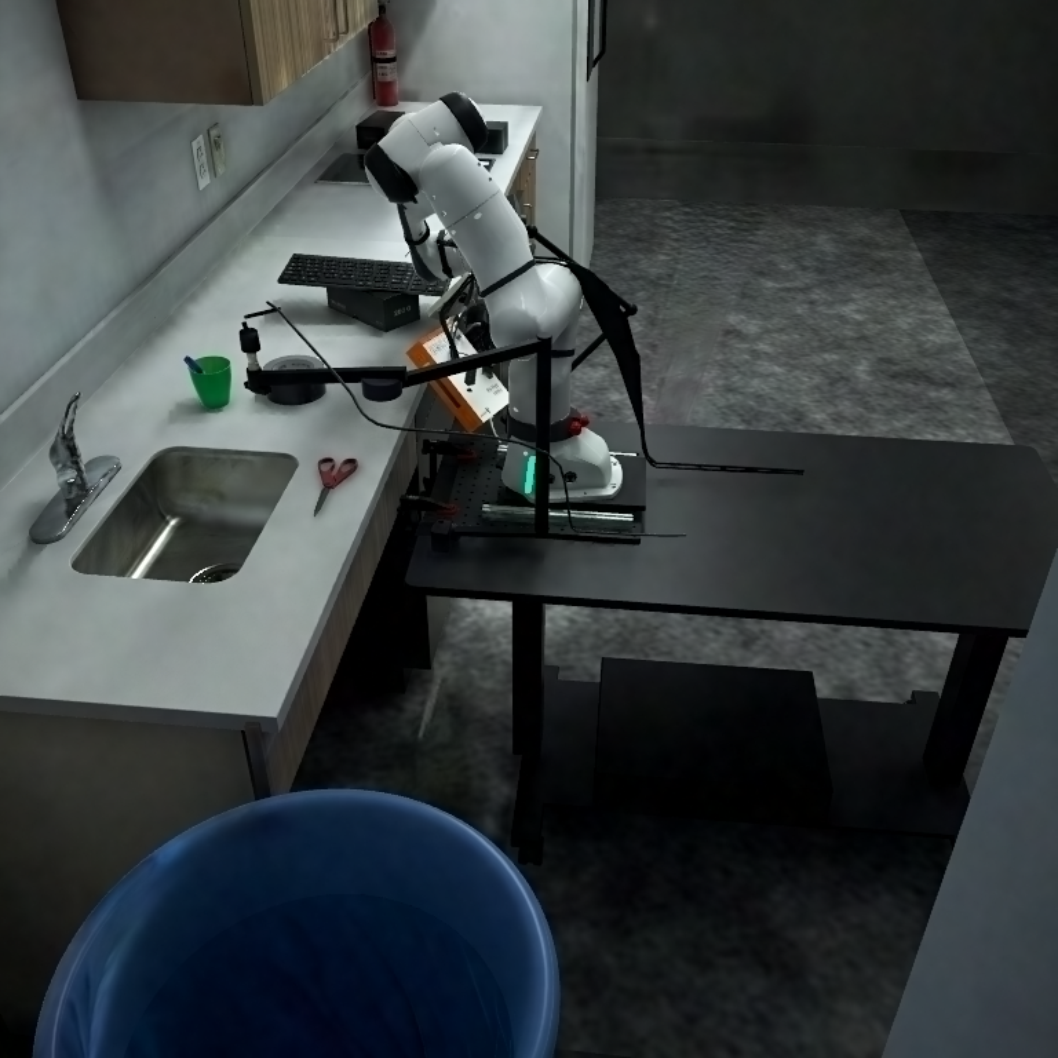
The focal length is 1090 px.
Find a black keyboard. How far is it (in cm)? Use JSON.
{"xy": [321, 269], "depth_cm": 238.2}
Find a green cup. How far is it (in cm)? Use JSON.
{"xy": [212, 397], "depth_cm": 203.0}
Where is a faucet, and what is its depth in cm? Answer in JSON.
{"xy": [105, 466], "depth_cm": 185.1}
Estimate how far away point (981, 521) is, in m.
2.003
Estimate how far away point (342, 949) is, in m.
1.460
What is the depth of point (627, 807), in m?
2.253
